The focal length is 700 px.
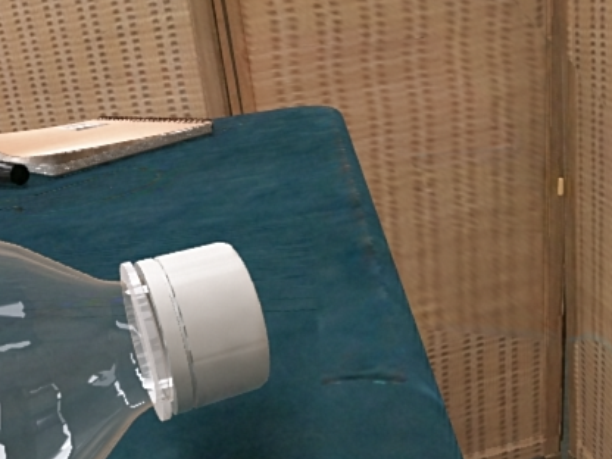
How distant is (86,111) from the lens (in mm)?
1051

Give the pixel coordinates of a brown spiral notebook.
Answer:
(89, 140)

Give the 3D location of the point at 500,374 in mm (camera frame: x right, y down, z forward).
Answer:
(317, 241, 1199)

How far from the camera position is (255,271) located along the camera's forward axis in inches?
10.33

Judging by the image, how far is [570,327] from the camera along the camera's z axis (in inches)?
46.93

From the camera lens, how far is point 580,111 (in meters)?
1.05

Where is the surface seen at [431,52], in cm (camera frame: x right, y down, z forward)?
(17.4, -25.3, 102.8)

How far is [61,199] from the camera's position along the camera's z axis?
42.5cm

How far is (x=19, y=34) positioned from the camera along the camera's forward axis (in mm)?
1051

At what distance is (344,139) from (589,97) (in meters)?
0.65

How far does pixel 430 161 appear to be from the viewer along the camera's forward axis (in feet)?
3.50

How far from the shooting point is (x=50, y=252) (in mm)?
319

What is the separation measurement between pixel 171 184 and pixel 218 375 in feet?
0.99

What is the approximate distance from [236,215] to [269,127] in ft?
0.82
